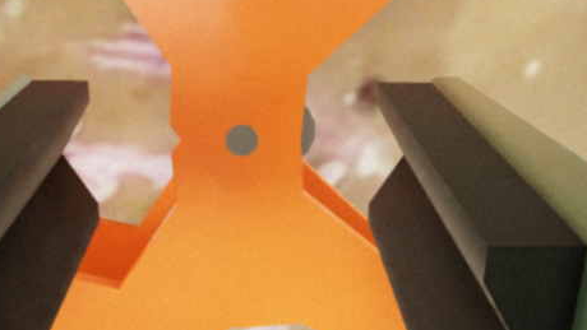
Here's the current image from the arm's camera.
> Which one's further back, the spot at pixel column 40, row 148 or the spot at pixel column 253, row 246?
the spot at pixel column 253, row 246
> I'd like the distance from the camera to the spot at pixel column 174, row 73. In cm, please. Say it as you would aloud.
eleven centimetres
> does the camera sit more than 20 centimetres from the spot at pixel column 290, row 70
no
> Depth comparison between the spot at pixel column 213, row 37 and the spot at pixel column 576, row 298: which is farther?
the spot at pixel column 213, row 37
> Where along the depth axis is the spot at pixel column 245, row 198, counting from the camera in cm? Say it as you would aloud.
eleven centimetres
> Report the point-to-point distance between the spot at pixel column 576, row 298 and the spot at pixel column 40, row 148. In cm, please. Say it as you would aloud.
five centimetres
